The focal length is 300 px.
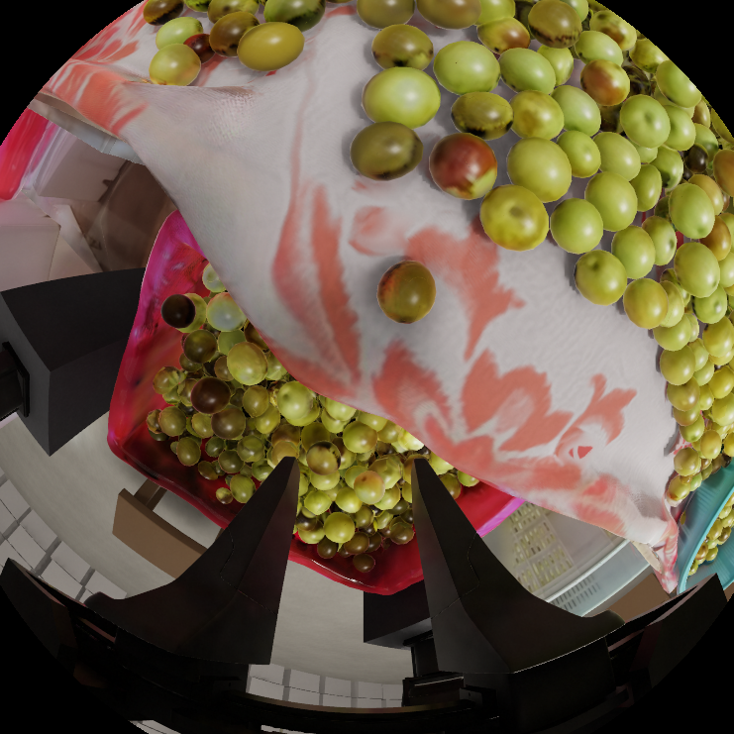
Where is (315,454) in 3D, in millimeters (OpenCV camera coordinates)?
(-45, 76, 248)

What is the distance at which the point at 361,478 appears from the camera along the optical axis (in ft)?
0.884

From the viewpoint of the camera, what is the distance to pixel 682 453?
0.163 meters

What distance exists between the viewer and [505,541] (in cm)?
58.7

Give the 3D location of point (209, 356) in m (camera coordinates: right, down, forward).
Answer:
(-0.129, -0.009, 0.220)

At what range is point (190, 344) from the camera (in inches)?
8.19

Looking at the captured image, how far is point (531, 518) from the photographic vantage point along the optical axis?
1.889 feet

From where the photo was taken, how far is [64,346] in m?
0.185

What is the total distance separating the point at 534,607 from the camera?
40 mm

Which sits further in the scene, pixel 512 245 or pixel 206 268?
pixel 206 268

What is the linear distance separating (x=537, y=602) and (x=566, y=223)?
0.151 metres

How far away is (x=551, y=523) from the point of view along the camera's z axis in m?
0.519

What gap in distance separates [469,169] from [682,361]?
0.677 ft

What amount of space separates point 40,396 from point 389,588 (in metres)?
0.460

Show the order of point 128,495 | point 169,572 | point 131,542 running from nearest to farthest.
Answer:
point 128,495, point 131,542, point 169,572

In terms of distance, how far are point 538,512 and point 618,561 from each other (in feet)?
1.193

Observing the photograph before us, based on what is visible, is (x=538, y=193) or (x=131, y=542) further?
(x=131, y=542)
